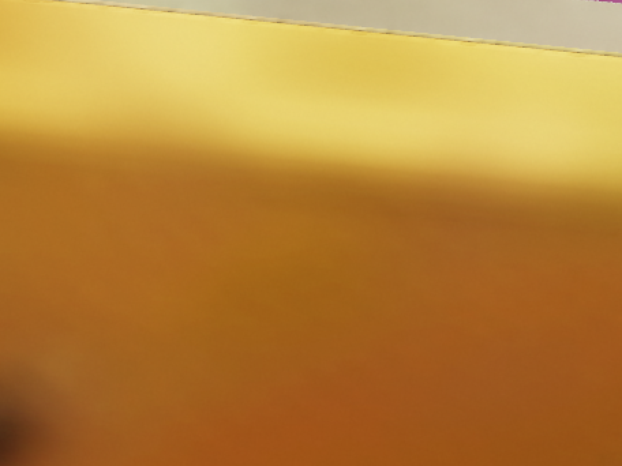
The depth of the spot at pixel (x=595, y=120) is 0.366 m.
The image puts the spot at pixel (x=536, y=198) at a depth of 0.373 m.
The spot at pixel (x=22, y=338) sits 0.389 m from the camera.
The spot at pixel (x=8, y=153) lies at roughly 0.372 m from the camera.
